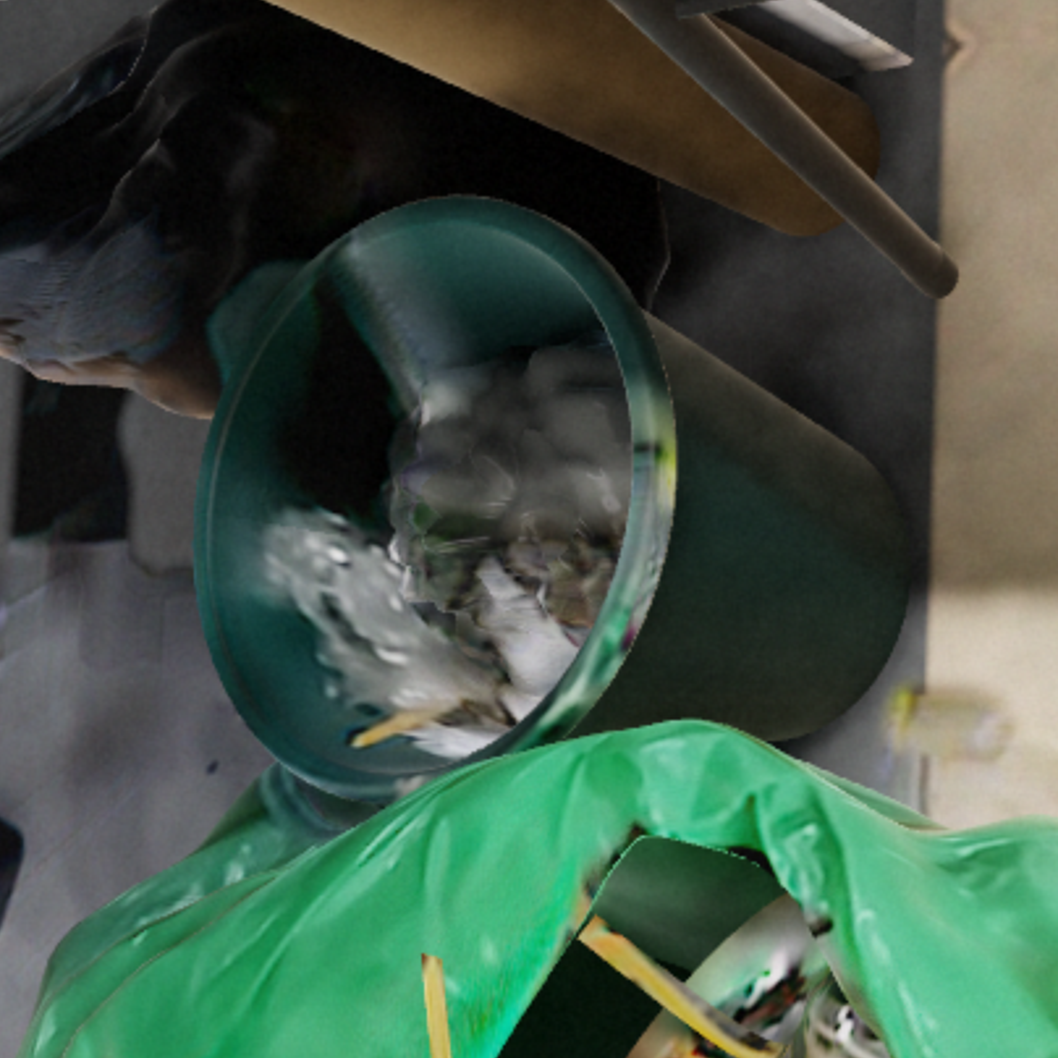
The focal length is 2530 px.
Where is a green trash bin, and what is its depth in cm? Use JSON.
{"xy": [475, 498], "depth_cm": 136.0}
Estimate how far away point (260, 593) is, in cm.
135.2
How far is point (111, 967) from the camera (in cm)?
126.3
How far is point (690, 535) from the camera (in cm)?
124.0
